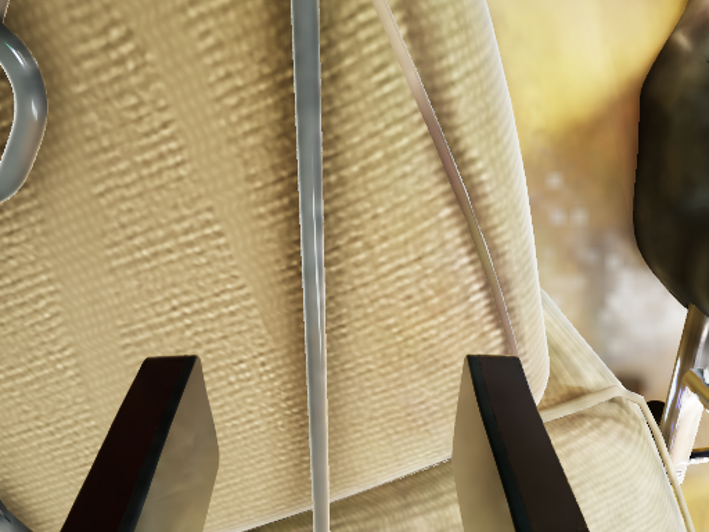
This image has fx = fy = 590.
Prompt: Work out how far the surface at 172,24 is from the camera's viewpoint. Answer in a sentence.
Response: Relative to the camera, the surface at 172,24 sits at a depth of 135 mm.

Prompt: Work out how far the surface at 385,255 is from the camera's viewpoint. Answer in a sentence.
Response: Relative to the camera, the surface at 385,255 sits at a depth of 164 mm.

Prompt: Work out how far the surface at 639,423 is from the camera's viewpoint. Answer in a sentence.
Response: Relative to the camera, the surface at 639,423 sits at a depth of 253 mm.

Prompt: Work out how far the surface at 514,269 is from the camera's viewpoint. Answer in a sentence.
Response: Relative to the camera, the surface at 514,269 sits at a depth of 181 mm.

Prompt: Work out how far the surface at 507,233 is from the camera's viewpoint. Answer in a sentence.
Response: Relative to the camera, the surface at 507,233 sits at a depth of 174 mm.

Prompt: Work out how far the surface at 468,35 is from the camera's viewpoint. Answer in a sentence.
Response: Relative to the camera, the surface at 468,35 sits at a depth of 150 mm.

